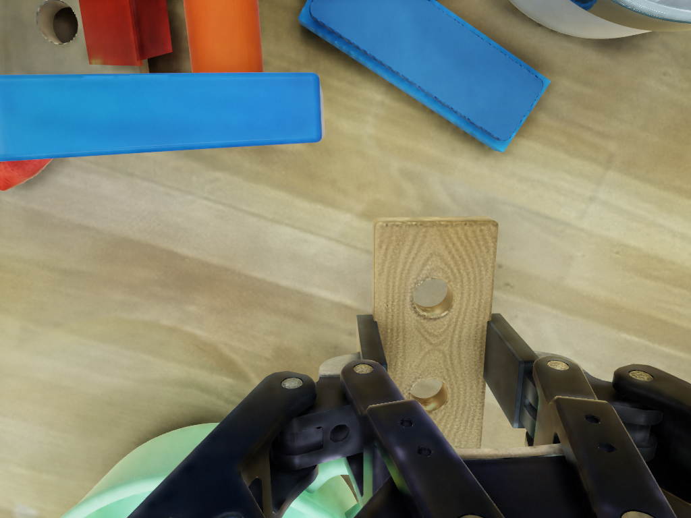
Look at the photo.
How far should you strafe to line up with the blue rectangular block seen at (428, 36)?
Answer:
Right by 2 millimetres
Seen from my wrist camera, is the blue rectangular block seen at (428, 36) above or below my line, and how far?
Answer:
Up by 106 millimetres
